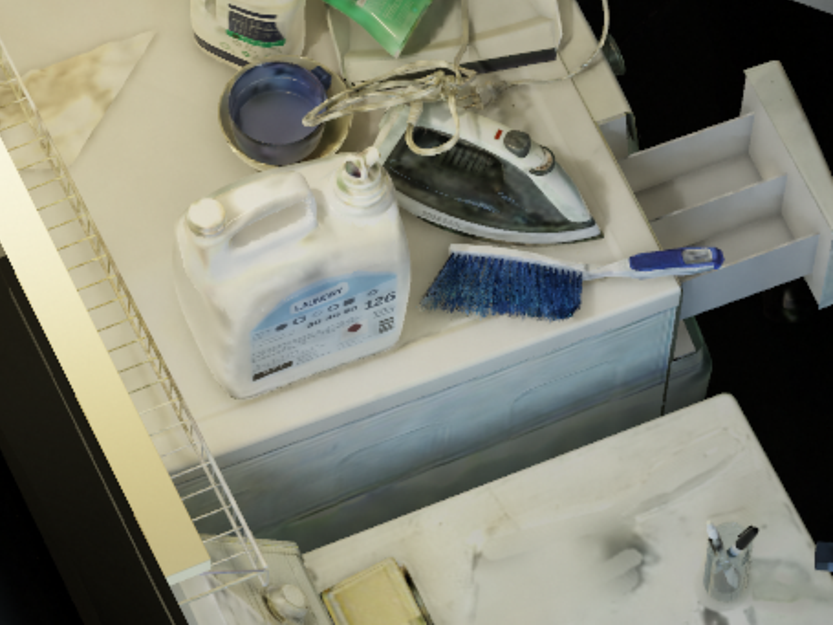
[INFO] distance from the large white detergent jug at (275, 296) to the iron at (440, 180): 0.3 meters
